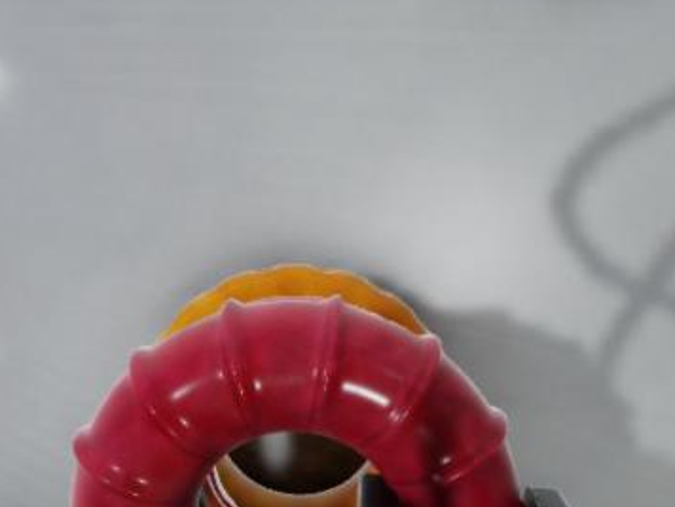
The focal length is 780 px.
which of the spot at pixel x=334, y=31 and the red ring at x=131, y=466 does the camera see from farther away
The spot at pixel x=334, y=31, by depth.
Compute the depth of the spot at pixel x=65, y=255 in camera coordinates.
Its depth is about 22cm.
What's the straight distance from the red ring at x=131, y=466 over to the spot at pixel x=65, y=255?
Around 9cm.
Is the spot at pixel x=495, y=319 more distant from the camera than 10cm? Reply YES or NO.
YES.
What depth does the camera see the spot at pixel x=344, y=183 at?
Roughly 21cm.
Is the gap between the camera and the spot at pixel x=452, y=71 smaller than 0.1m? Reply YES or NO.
NO.
